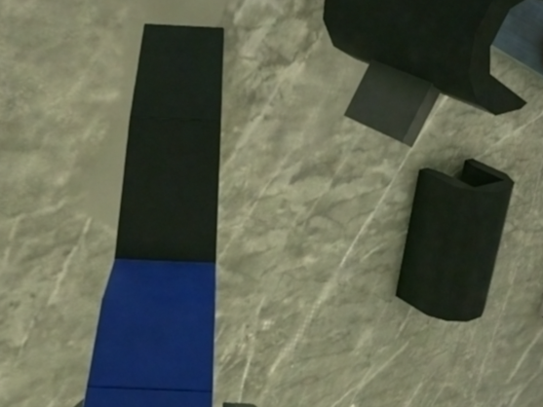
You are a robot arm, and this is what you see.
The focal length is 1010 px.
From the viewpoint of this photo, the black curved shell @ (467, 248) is 0.524 metres away.
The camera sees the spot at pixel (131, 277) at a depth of 0.148 metres.
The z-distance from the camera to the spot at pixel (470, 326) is 0.623 metres.
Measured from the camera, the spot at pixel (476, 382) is 0.653 metres away.
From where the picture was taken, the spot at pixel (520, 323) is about 0.659 metres away.
